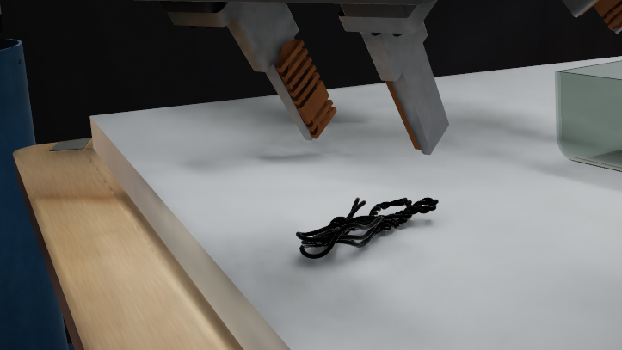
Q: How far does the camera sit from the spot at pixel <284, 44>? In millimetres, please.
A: 383
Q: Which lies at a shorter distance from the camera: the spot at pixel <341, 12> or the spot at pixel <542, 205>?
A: spot at pixel <341, 12>
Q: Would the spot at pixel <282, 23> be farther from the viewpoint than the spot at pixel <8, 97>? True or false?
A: False
